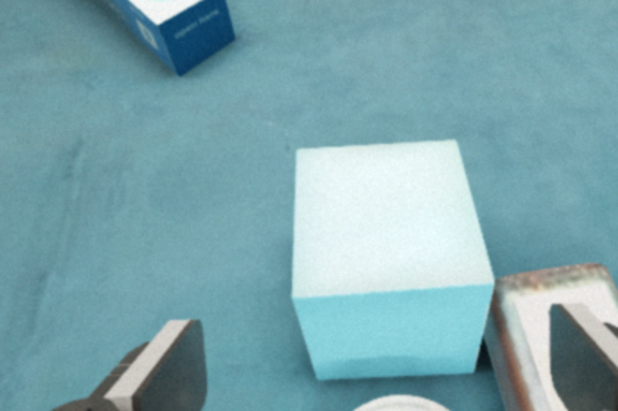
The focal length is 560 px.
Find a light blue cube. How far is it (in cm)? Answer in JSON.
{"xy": [366, 231], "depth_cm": 20.7}
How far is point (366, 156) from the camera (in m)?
0.232
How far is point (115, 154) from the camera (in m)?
0.327
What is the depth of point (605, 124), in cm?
33.0
